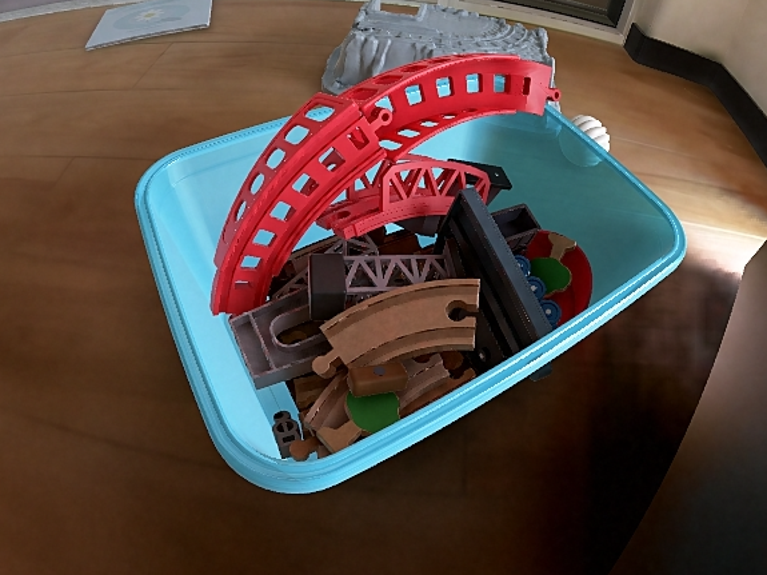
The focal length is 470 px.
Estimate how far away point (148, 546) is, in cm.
25.0
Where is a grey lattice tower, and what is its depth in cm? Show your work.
Pixel: (331, 276)
Edge pixels: (308, 288), (464, 271)
Span in the image = √((464 − 308)² + (288 − 271)²) = 157 px
Actual span ≈ 9.7 cm
Distance from the camera = focal length × actual span / span in the image = 470 × 9.7 / 157 = 29.0 cm
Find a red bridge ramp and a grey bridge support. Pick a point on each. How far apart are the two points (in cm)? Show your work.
Red bridge ramp: pixel (326, 134), depth ≈ 27.3 cm
Grey bridge support: pixel (263, 342), depth ≈ 29.1 cm
Gap in the image plane ≈ 13.3 cm
Depth gap = 29.1 − 27.3 = 1.8 cm
Total distance = √(gap in the image plane² + depth gap²) = √(13.3² + 1.8²) = 13.4 cm
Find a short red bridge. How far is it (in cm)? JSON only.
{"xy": [366, 202], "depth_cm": 33.1}
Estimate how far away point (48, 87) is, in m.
0.598
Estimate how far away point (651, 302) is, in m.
0.403
